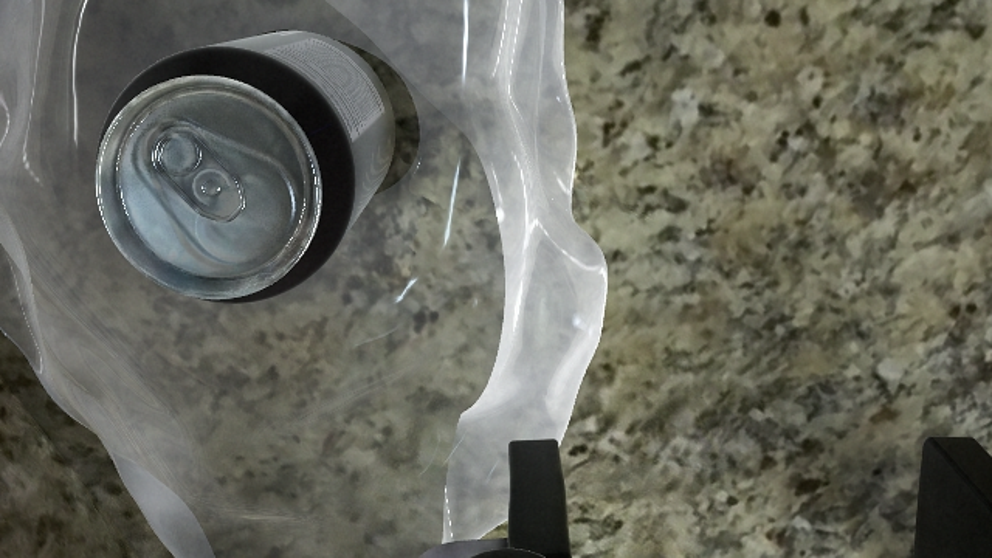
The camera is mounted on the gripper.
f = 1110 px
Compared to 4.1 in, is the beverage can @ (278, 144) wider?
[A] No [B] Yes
[A] No
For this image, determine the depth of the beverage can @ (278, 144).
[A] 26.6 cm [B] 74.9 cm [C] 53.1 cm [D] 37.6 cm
[A] 26.6 cm
